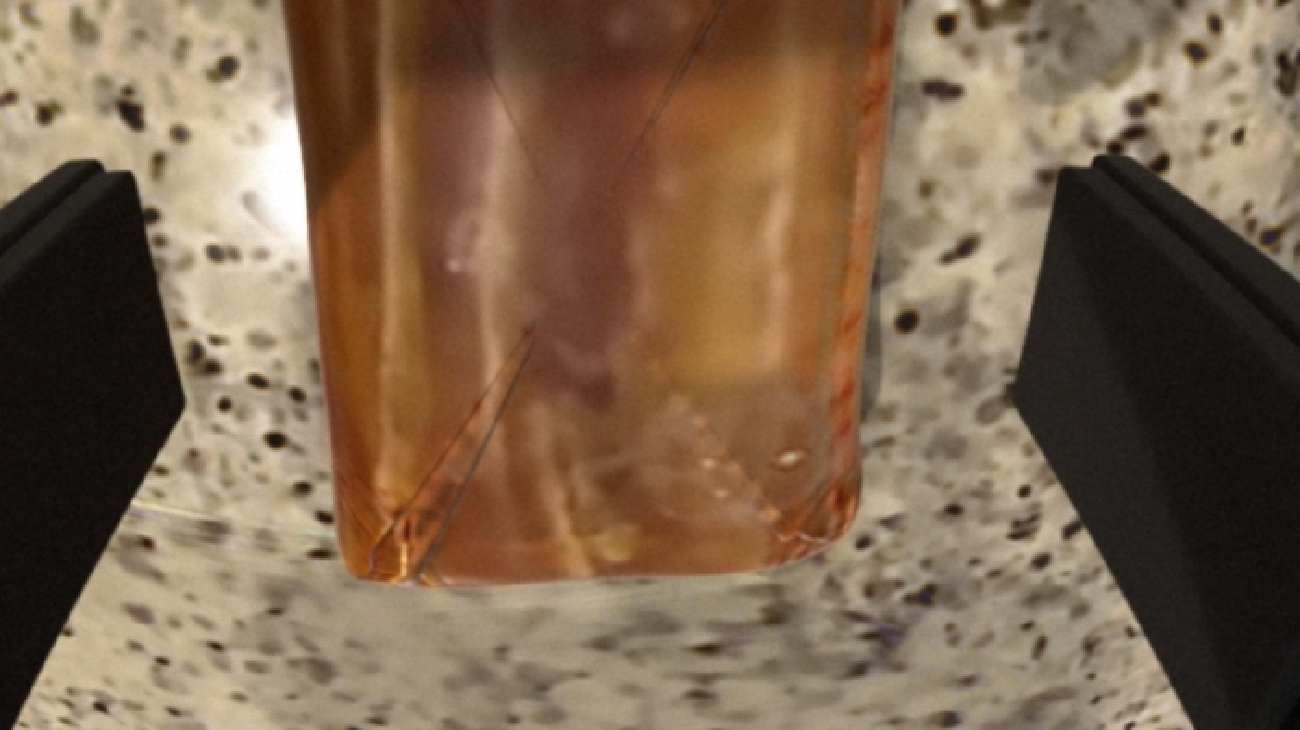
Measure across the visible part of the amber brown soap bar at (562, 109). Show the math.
Physical span ≈ 5.7 cm
Edge pixels: (296, 122), (892, 93)
Apparent span = √((892 - 296)² + (122 - 93)²) = 597 px
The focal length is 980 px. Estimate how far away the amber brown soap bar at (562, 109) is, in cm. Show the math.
Depth = focal length × physical span / apparent span = 980 × 5.7 / 597 = 9.4 cm
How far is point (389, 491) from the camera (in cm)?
10.5
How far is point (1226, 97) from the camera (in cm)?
11.4
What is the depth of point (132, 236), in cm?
6.9
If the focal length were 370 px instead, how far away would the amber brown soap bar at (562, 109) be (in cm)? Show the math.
Depth = focal length × physical span / apparent span = 370 × 5.7 / 597 = 3.5 cm
